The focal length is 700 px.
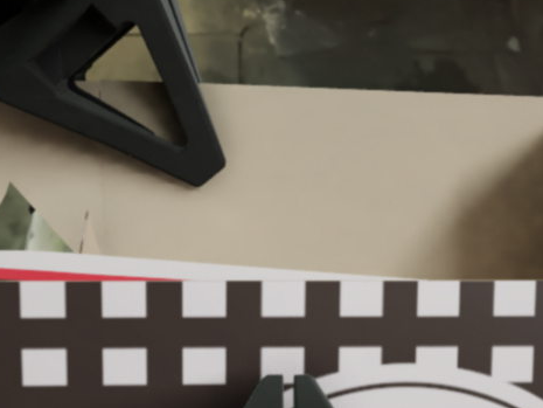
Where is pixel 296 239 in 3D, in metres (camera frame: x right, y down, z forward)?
(0.009, 0.013, 0.264)

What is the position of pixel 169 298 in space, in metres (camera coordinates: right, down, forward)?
(-0.017, 0.016, 0.119)

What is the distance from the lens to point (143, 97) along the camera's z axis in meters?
0.255

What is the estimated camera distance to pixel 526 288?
121mm

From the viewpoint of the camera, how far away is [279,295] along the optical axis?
119mm

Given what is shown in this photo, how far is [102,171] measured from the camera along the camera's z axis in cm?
26.2

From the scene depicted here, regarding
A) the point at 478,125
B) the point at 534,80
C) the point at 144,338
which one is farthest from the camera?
the point at 534,80

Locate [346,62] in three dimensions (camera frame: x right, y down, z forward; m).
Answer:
(0.167, -0.316, 1.554)

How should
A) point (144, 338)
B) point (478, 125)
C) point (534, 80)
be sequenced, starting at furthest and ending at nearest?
point (534, 80), point (478, 125), point (144, 338)

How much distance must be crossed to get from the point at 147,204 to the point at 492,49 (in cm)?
146.8

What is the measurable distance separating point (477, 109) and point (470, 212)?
0.039 meters

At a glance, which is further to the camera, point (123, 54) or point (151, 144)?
point (123, 54)

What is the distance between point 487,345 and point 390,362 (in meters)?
0.017

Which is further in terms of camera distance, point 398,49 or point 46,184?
point 398,49

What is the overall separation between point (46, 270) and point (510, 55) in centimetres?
158.8

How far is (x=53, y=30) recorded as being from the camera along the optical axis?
0.727ft

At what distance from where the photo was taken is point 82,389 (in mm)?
120

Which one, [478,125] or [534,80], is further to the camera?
[534,80]

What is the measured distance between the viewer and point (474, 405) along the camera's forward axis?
4.80 inches

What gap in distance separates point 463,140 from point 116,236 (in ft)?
0.439

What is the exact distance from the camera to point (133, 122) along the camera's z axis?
10.10 inches

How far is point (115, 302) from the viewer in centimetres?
11.8
